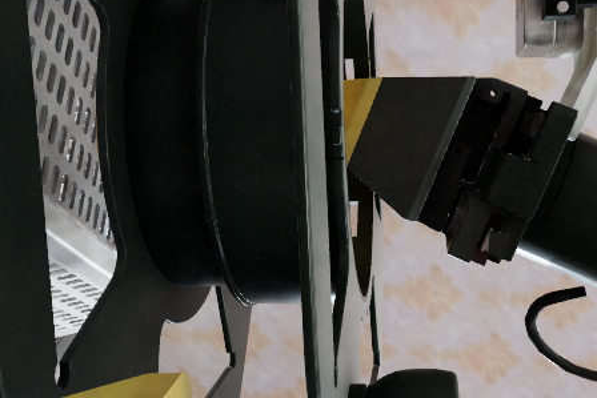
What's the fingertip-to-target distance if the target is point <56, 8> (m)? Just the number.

0.226

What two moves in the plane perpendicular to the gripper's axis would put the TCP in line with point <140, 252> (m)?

left: 0.072, down: 0.058

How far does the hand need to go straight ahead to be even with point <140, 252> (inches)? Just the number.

4.6

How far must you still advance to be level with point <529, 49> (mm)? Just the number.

233

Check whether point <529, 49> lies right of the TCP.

Yes.

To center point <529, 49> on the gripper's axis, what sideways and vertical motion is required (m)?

right: 0.061, down: 0.034

